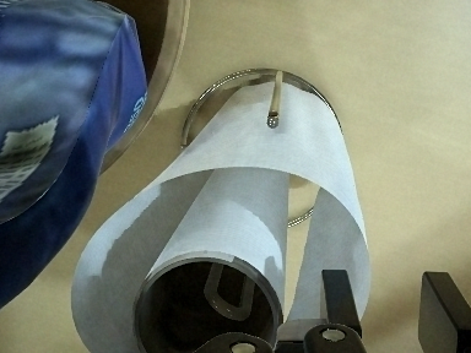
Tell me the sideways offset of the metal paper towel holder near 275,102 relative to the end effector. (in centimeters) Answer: 3.3cm to the left.
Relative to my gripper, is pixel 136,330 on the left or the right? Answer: Left.
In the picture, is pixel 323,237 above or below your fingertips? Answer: Above.
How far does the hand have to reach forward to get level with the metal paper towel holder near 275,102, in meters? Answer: Approx. 0.107m.
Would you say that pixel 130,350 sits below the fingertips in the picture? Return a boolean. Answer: True.
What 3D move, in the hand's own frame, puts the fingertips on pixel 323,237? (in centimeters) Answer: 0.9cm to the left, 2.6cm down and 13.4cm forward.
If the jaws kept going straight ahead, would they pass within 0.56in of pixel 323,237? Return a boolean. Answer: False
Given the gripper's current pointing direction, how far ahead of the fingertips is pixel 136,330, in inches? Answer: Approx. 0.3in.
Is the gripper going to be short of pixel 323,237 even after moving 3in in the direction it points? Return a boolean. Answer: True
